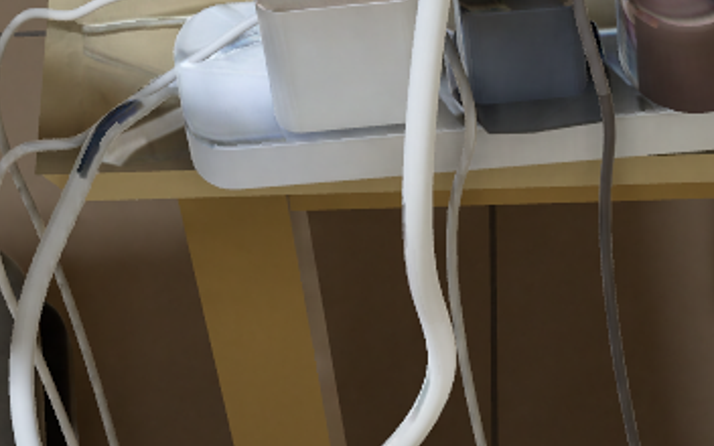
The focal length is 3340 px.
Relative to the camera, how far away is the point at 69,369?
1.838 meters

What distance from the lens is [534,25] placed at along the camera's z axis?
1.030 metres

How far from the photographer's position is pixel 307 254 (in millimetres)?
1231

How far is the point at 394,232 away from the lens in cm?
196.5

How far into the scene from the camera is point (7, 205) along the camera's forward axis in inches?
78.59

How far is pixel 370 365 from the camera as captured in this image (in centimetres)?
191.7

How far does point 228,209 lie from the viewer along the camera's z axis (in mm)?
1164

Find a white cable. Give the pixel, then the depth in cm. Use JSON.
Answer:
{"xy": [461, 347], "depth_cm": 117.0}

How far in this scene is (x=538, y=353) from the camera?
1.913m

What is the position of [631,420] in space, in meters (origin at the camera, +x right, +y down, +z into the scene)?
(0.098, 0.070, 1.190)

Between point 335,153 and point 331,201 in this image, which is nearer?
point 335,153

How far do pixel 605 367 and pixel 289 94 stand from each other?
0.876m

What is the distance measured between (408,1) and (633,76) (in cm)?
9.3

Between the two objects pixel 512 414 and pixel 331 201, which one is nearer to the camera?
pixel 331 201

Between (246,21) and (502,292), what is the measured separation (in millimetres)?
865

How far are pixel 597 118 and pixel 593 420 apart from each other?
83.9 cm

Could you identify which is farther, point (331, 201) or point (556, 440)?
point (556, 440)

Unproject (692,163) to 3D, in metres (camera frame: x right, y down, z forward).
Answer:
(0.110, -0.020, 1.099)
